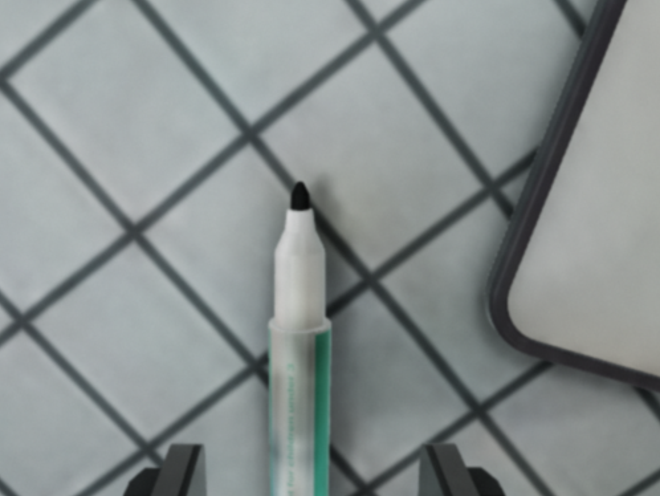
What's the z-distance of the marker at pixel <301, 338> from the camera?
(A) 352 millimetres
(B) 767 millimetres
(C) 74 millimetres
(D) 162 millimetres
(D) 162 millimetres
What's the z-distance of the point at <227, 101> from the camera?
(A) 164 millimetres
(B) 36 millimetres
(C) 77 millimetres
(A) 164 millimetres
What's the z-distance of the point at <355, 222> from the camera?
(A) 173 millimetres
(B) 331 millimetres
(A) 173 millimetres
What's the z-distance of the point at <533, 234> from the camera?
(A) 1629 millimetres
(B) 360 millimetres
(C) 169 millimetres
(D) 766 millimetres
(C) 169 millimetres
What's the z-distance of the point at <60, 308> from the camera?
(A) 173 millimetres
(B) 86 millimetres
(A) 173 millimetres
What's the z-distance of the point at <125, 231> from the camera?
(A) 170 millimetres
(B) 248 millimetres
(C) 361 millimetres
(A) 170 millimetres
